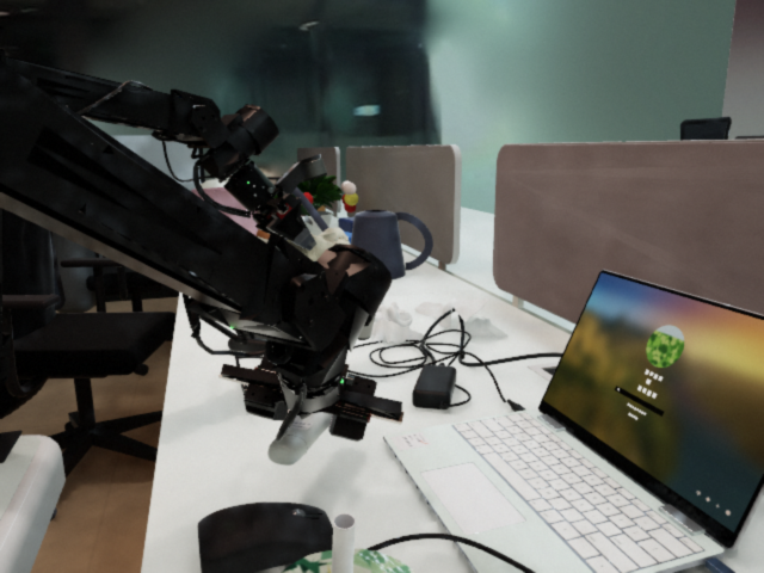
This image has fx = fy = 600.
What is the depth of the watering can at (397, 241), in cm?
165.0
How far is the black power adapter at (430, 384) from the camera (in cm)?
82.1
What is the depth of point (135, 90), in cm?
73.9
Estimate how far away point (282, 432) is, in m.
0.478
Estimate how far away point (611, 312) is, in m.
0.718
